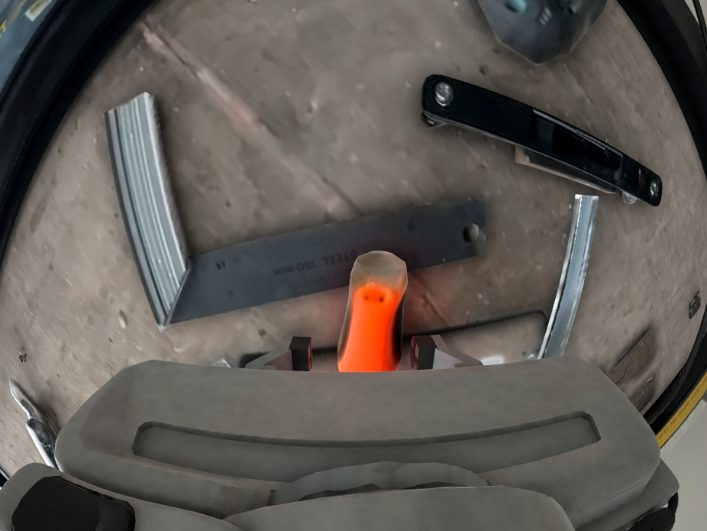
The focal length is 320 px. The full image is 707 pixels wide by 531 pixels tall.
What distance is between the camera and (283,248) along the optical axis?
160 millimetres

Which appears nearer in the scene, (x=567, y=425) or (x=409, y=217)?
(x=567, y=425)

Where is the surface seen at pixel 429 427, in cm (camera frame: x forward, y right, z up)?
(8.4, 2.2, -4.7)

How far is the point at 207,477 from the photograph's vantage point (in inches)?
2.38

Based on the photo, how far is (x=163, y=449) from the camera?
2.77 inches

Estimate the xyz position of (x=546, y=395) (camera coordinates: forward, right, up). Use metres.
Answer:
(0.093, 0.068, -0.045)

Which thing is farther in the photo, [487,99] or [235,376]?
[487,99]

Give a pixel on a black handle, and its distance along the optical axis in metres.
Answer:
(482, 105), 0.136 metres

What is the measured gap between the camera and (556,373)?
0.341 feet

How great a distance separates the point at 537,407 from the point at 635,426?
3.8 centimetres

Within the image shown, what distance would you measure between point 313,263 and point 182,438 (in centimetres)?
10.5

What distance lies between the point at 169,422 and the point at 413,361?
12.1cm

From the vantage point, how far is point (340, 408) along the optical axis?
9.3 cm

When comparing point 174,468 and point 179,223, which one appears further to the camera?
point 179,223

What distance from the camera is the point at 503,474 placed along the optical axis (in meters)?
0.064

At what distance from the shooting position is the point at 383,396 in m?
0.099

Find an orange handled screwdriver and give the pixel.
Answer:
[370, 337]

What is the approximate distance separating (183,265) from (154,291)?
1.03 inches

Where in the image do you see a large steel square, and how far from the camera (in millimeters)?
[139,131], 134 millimeters

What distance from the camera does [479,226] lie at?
162 millimetres

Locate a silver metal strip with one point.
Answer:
(573,282)
